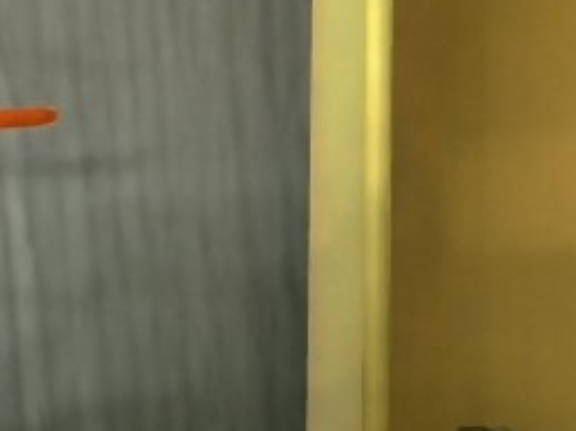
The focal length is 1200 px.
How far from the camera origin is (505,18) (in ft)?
0.457

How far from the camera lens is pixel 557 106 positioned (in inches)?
5.47

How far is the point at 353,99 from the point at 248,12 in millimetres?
61

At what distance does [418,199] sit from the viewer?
0.442ft

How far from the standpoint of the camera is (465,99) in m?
0.138

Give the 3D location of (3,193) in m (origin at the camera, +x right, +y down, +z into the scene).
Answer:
(-0.033, -0.003, 0.138)

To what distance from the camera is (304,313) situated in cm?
13.9

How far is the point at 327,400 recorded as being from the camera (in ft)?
0.334

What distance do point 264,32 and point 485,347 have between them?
0.044 m

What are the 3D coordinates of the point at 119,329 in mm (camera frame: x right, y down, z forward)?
(-20, 13, 138)

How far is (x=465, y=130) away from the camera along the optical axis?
137mm

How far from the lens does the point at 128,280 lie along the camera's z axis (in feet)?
0.453

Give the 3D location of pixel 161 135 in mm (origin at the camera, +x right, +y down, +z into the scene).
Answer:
(-15, -9, 140)

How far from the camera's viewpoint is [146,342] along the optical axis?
13.8cm
